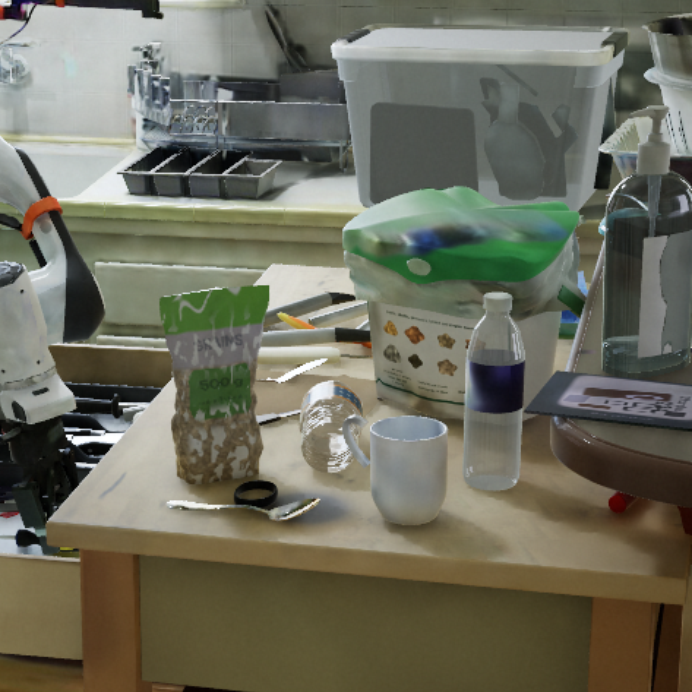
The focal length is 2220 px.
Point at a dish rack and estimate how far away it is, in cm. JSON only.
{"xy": [315, 126], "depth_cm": 389.5}
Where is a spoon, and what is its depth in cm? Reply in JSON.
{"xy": [296, 511], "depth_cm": 233.5}
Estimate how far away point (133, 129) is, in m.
4.186
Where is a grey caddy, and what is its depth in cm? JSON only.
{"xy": [240, 170], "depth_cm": 382.9}
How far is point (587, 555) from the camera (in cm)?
223.5
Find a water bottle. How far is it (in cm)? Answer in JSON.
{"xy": [502, 401], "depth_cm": 237.0}
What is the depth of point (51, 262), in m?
2.766
